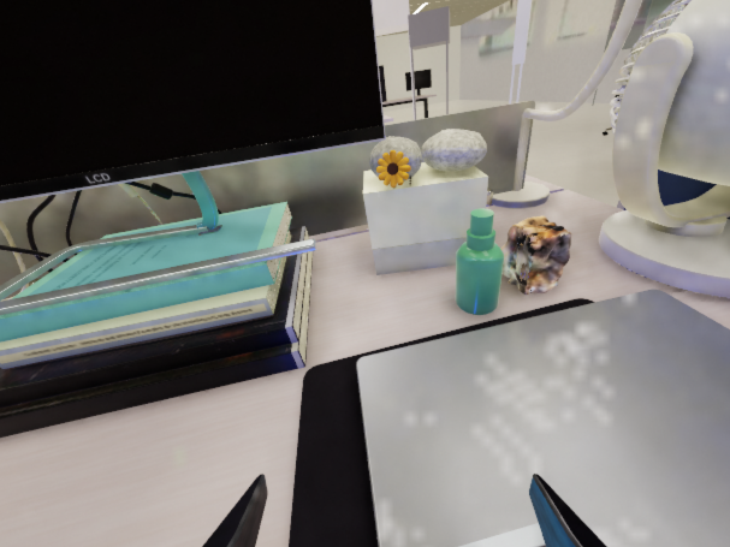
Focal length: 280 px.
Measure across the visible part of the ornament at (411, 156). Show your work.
Physical span ≈ 13.7 cm
Opposite edges: (370, 167), (483, 138)
Apparent span = √((483 - 370)² + (167 - 138)²) = 117 px
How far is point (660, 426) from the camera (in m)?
0.177
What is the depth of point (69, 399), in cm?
24.9
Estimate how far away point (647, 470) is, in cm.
15.9
